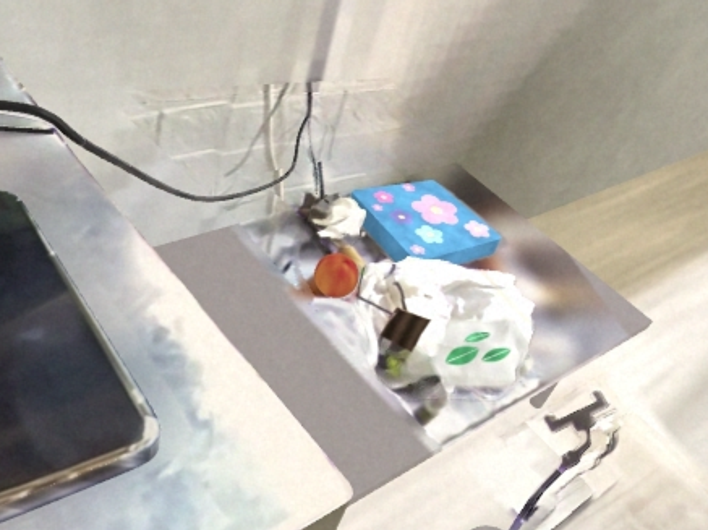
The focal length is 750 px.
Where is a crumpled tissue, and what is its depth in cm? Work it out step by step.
Position in the image: (334, 232)
Edge pixels: (309, 212), (357, 236)
Size in the image = √((357 - 309)² + (236 - 212)²) = 54 px
Real size ≈ 8.6 cm
Distance from the camera = focal length · real size / size in the image = 750 · 8.6 / 54 = 119.4 cm
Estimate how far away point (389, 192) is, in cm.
130.8
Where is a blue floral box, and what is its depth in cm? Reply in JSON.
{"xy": [399, 224], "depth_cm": 124.8}
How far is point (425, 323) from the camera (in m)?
1.036
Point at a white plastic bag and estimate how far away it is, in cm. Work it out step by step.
Position in the image: (435, 307)
Edge pixels: (353, 328), (534, 328)
Size in the image = 534 - 353 = 181 px
Real size ≈ 27.2 cm
Distance from the camera = focal length · real size / size in the image = 750 · 27.2 / 181 = 112.7 cm
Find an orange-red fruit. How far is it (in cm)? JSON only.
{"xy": [339, 274], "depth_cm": 108.3}
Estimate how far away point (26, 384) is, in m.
0.274
